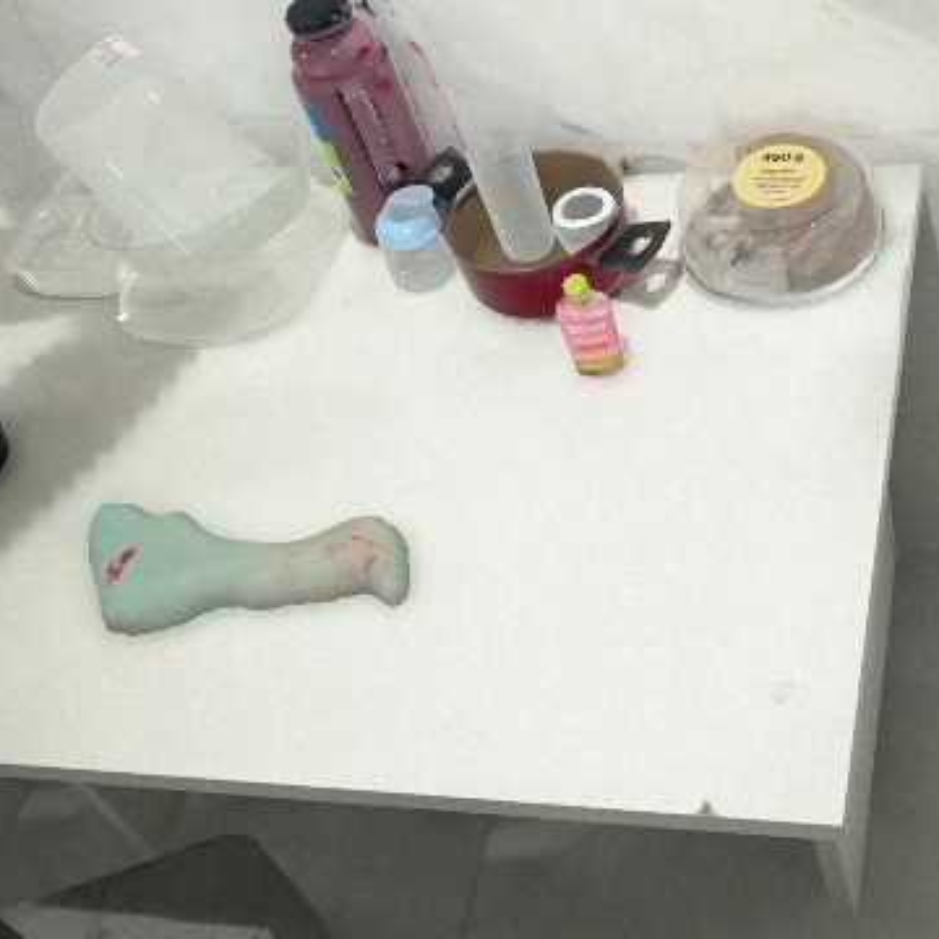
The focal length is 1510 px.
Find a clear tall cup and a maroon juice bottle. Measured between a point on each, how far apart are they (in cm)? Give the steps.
Clear tall cup: pixel (525, 228), depth ≈ 148.8 cm
Maroon juice bottle: pixel (366, 170), depth ≈ 150.8 cm
Difference in the image plane ≈ 17.2 cm
Depth difference = 150.8 - 148.8 = 2.0 cm
Straight-line distance = sqrt(difference in the image plane^2 + depth difference^2) = sqrt(17.2^2 + 2.0^2) = 17.3 cm
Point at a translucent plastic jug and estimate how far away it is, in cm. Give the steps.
Pixel: (118, 118)
Opposite edges: (99, 199), (199, 99)
Size in pixels = sqrt((199 - 99)^2 + (199 - 99)^2) = 141 px
Actual size ≈ 14.0 cm
Distance = focal length * actual size / size in pixels = 1510 * 14.0 / 141 = 149.9 cm
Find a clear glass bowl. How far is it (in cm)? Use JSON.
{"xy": [191, 246], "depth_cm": 147.4}
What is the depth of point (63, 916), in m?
1.608
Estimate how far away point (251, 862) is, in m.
1.607
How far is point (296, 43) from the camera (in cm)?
144.0
